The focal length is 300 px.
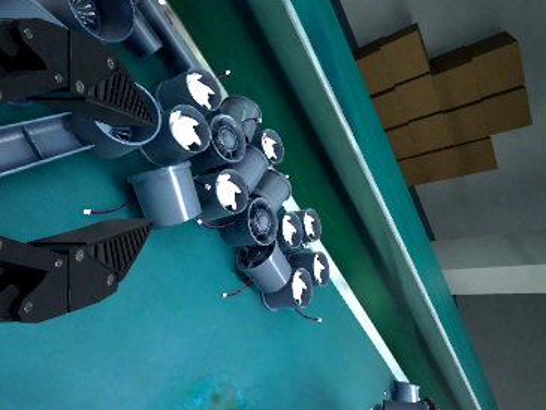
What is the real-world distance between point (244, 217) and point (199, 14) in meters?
0.33

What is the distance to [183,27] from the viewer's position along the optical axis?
1.329 ft

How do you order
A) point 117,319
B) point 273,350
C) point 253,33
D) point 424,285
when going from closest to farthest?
1. point 117,319
2. point 273,350
3. point 253,33
4. point 424,285

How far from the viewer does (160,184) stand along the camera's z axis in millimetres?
285

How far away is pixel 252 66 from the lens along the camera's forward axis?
542 millimetres

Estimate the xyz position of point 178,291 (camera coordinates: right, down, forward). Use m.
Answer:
(-0.100, 0.090, 0.341)

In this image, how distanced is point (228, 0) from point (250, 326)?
542 mm

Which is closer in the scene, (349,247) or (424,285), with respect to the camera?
(349,247)

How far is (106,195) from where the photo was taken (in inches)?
11.60

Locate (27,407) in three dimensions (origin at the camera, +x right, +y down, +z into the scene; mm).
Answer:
(-169, 138, 234)

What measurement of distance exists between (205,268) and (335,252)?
0.38m

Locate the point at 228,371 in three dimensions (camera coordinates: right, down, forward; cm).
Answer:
(-5.0, 19.2, 37.8)

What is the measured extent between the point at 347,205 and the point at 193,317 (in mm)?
536

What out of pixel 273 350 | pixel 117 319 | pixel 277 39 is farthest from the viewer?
pixel 277 39

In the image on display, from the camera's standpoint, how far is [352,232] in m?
0.78

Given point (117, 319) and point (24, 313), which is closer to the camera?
point (24, 313)

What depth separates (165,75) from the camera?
370 mm

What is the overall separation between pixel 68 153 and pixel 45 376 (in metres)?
0.17

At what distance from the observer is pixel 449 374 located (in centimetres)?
134.5

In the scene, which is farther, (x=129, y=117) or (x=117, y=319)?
(x=117, y=319)

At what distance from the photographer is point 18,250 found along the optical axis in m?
0.10

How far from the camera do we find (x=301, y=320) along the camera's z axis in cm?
51.5

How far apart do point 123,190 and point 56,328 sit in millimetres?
124
